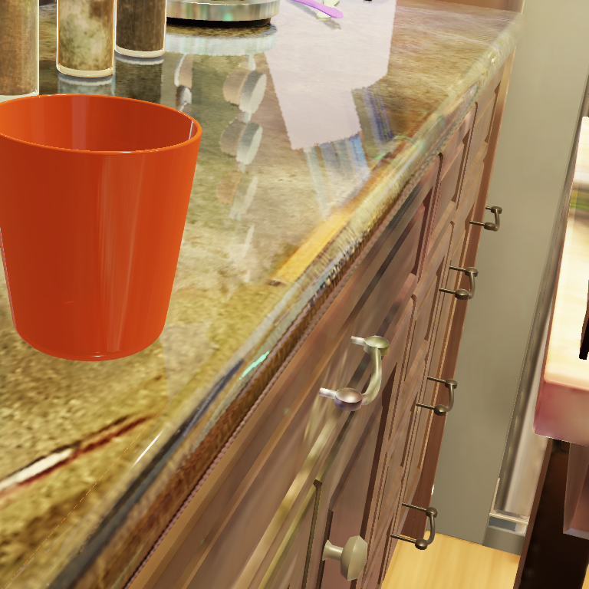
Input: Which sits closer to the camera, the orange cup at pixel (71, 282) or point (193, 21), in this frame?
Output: orange cup at pixel (71, 282)
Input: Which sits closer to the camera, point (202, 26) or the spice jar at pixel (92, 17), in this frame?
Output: spice jar at pixel (92, 17)
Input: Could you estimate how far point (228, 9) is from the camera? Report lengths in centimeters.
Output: 103.0
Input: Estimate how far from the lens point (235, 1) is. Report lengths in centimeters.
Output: 104.5
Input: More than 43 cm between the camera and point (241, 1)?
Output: Yep
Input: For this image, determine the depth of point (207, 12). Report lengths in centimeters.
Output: 102.3
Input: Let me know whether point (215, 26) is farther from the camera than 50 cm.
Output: Yep
